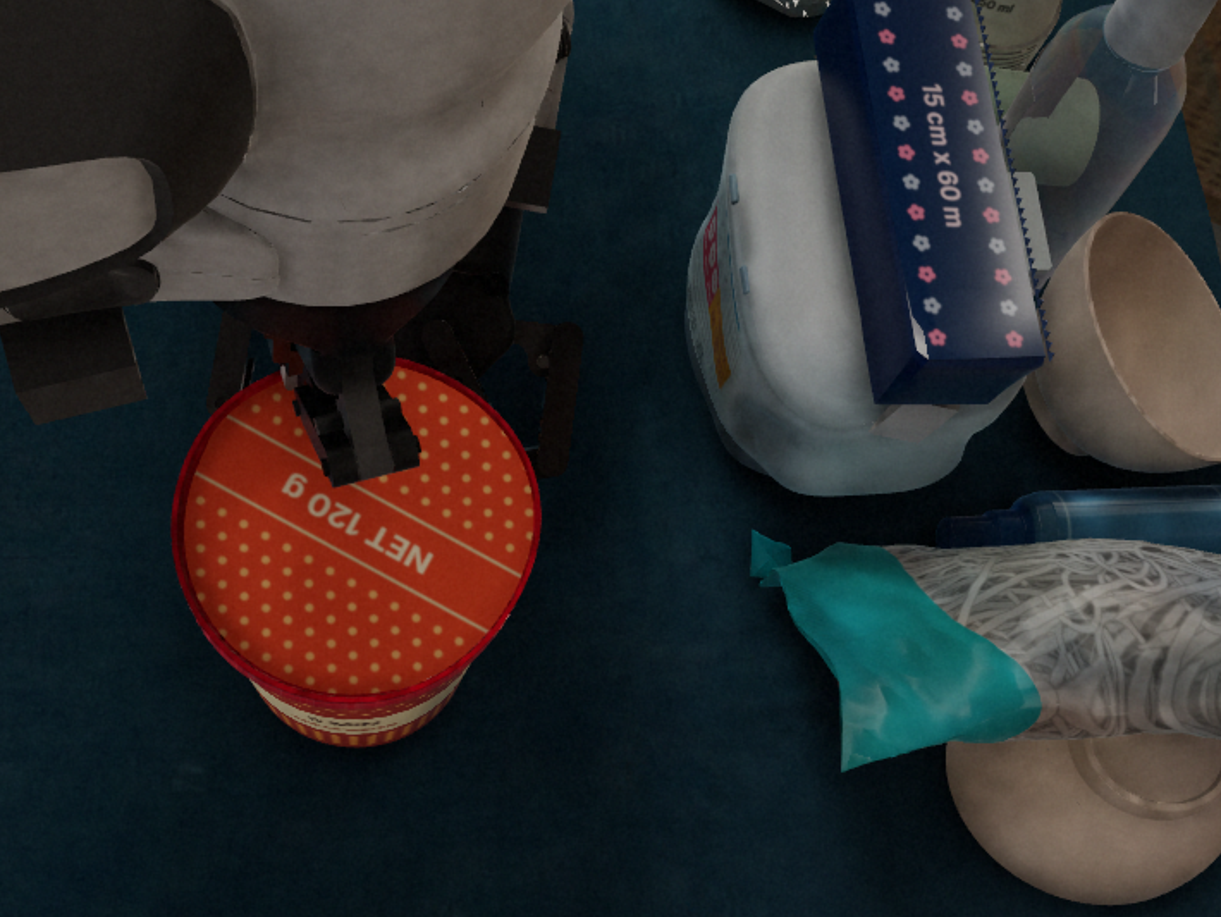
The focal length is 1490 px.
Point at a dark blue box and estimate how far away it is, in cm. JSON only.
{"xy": [957, 339], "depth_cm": 49.8}
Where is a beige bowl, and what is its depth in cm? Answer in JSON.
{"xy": [1156, 315], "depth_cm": 66.6}
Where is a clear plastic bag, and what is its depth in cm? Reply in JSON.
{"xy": [1020, 640], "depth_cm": 51.1}
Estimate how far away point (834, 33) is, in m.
0.551
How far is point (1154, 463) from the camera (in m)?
0.608
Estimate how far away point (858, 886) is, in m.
0.596
